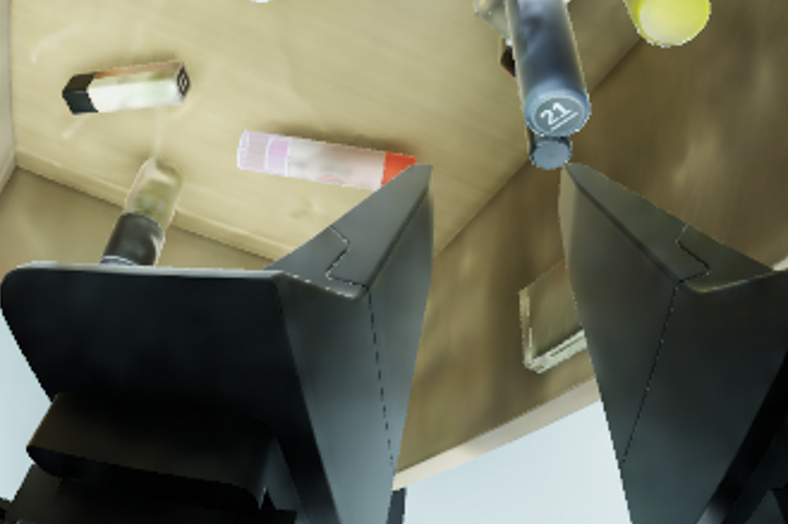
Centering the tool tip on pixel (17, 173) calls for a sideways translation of 9 inches to the left.
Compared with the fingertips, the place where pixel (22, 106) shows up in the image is higher.
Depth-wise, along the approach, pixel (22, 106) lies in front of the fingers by 4 inches.
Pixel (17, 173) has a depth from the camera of 10 inches.
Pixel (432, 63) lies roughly 4 inches from the fingertips.
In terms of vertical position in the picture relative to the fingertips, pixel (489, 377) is further down.
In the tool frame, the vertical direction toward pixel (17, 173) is down.
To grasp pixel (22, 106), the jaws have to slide left.
